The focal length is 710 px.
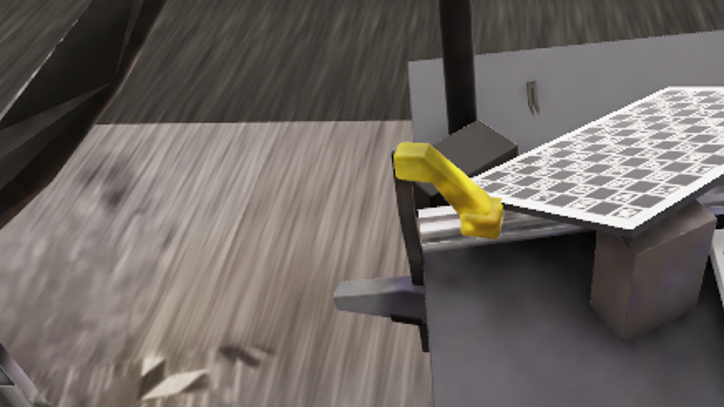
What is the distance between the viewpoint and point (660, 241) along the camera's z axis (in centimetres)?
44.9

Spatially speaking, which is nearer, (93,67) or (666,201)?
(93,67)

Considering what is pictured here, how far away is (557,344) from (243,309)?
4.903 feet

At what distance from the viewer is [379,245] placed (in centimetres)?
202.5

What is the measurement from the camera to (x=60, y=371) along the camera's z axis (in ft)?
6.217

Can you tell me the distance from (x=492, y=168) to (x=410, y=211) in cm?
10.5

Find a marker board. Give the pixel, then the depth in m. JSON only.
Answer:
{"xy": [676, 163], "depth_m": 0.502}

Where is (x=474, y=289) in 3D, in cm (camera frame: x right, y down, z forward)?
(9.1, 6.9, 57.0)

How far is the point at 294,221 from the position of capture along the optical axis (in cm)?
214.8

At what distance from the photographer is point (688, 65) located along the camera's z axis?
747 millimetres

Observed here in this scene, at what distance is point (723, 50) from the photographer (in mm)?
759

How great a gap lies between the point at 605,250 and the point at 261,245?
1.680 m

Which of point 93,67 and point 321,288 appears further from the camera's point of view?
point 321,288

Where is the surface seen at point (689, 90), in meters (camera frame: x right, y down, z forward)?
(0.331, -0.114, 0.679)

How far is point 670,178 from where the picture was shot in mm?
479

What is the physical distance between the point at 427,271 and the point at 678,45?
43.4 cm

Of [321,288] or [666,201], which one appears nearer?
[666,201]

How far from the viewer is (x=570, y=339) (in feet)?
1.712
